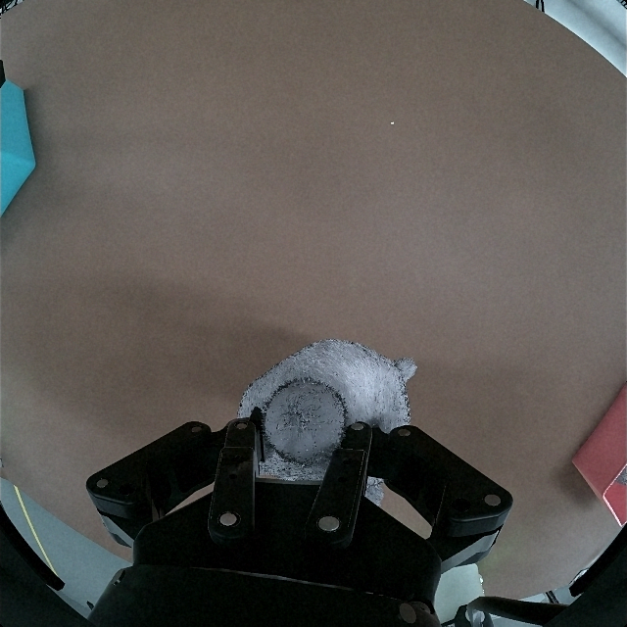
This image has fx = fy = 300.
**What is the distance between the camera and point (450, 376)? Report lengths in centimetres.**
Roughly 31.4 cm.

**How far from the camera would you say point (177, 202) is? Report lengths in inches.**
Roughly 11.5 in.

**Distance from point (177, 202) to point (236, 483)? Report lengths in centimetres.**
Roughly 30.0 cm.

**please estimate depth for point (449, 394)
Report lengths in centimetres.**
Roughly 31.7 cm.

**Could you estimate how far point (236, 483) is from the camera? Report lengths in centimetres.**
Roughly 7.7 cm.

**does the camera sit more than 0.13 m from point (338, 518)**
No.

